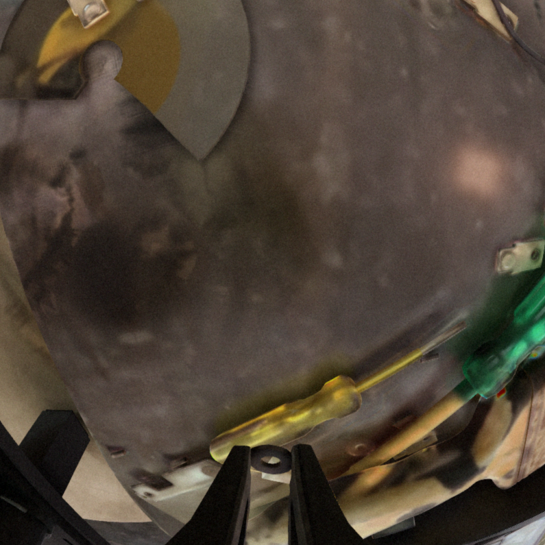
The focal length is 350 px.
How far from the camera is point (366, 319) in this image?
0.13m

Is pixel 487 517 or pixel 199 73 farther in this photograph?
pixel 487 517

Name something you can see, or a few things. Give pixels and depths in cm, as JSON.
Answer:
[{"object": "grey disc", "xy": [206, 14], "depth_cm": 8.6}, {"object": "yellow screwdriver", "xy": [264, 428], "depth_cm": 13.6}, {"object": "washer", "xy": [256, 452], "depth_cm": 8.8}, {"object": "small contact plate", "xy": [487, 15], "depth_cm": 8.3}]

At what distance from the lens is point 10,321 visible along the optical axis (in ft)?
0.90

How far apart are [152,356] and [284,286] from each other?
63 mm

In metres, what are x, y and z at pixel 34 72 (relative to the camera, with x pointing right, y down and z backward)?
(-0.085, -0.072, -0.090)

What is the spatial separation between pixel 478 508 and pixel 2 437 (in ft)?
1.05

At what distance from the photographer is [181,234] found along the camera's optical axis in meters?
0.12

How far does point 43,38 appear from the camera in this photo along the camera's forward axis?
0.279 feet

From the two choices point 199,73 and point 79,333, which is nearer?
point 199,73

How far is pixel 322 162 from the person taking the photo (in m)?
0.11

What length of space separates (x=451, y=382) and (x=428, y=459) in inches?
1.60

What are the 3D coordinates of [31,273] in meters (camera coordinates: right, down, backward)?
(-0.102, 0.001, -0.123)

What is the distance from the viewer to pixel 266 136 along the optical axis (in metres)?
0.10

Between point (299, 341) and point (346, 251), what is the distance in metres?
0.04

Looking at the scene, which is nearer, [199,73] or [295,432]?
[199,73]

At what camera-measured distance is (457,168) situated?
10.8 centimetres

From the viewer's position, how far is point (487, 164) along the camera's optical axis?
0.352 feet
